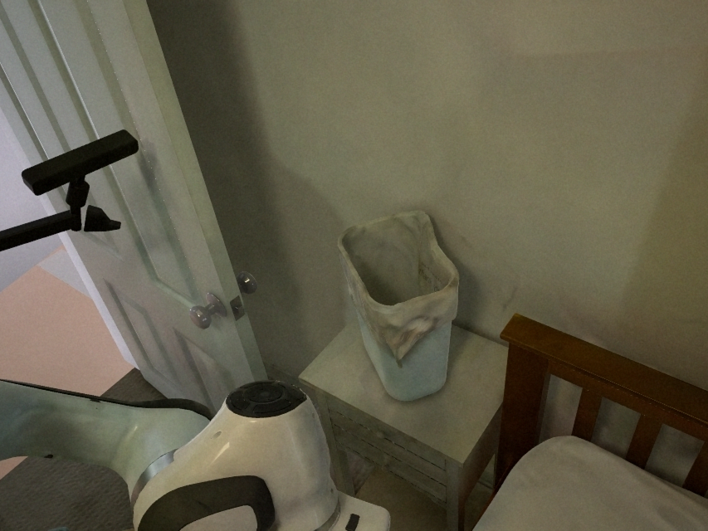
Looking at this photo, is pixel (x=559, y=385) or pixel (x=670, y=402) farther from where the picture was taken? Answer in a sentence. Pixel (x=559, y=385) is further.
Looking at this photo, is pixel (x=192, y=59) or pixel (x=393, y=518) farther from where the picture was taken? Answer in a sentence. Pixel (x=393, y=518) is further.
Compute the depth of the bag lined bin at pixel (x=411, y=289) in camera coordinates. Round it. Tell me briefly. 134 cm from the camera.
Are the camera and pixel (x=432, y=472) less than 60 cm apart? No
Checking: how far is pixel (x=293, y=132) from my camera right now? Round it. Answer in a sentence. Its depth is about 137 cm.
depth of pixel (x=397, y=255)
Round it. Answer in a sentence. That's 130 cm.
